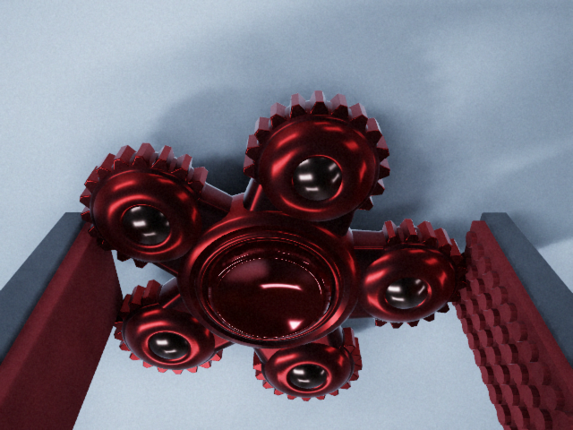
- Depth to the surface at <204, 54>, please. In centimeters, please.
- 8.7 cm.
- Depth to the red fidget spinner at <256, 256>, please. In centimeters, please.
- 8.6 cm.
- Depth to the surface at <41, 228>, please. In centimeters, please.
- 10.8 cm.
